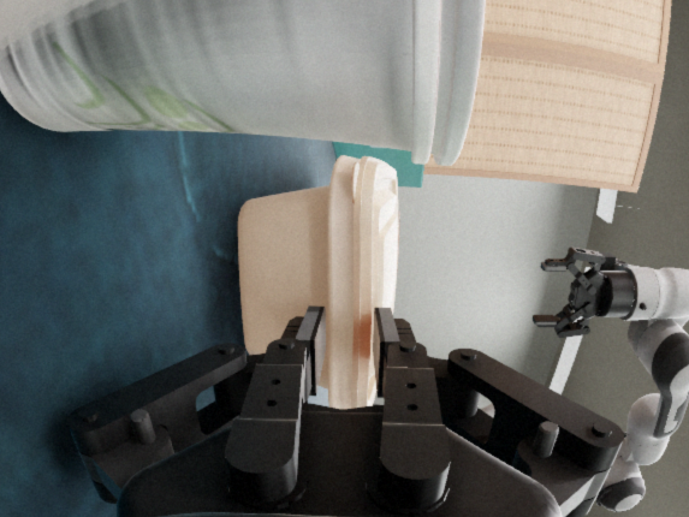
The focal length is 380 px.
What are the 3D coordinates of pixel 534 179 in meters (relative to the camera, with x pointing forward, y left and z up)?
(1.265, -0.705, 0.292)

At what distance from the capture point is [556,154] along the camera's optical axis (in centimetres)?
119.7

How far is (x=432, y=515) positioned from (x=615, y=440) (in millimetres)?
46

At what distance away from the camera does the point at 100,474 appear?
0.065 metres

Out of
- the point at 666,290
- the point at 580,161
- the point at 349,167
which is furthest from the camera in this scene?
the point at 580,161

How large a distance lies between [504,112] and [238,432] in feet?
4.395

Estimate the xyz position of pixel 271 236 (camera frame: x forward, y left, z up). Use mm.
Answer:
(167, 33, 10)

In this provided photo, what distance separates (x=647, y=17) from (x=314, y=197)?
1472mm

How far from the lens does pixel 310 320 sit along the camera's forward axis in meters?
0.139

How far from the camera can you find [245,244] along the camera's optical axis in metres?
0.173

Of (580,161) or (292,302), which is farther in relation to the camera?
(580,161)

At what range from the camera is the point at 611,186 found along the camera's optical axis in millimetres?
1206

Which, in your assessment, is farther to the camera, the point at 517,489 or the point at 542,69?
the point at 542,69

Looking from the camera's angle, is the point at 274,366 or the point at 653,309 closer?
the point at 274,366

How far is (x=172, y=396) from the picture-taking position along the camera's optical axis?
0.085 m

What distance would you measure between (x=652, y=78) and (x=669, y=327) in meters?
1.051

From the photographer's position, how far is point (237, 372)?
107 mm

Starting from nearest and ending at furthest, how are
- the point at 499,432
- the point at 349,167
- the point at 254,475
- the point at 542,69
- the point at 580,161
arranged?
the point at 254,475
the point at 499,432
the point at 349,167
the point at 542,69
the point at 580,161

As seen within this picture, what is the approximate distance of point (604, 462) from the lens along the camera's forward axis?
60 mm

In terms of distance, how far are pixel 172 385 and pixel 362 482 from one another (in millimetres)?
56

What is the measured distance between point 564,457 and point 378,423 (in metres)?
0.045

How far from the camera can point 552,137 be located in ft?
3.821

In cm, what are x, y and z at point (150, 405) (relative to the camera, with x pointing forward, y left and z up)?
(7.9, 4.7, -3.6)
